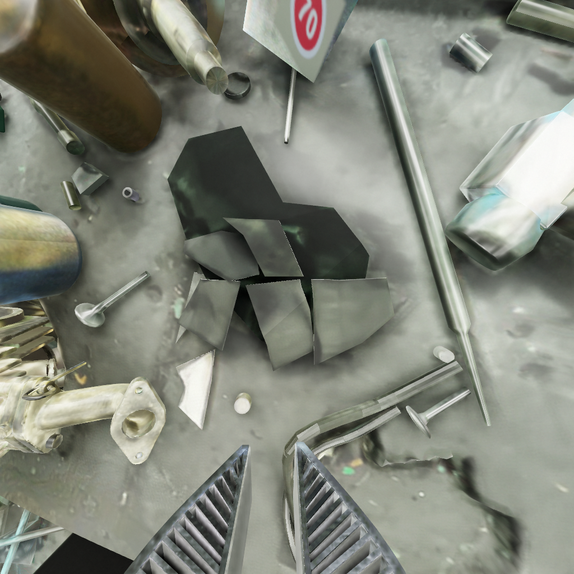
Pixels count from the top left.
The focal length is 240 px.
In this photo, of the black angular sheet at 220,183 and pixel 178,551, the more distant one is the black angular sheet at 220,183.
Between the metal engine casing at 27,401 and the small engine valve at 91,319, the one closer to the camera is the metal engine casing.
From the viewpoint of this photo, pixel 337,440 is 18 centimetres away.
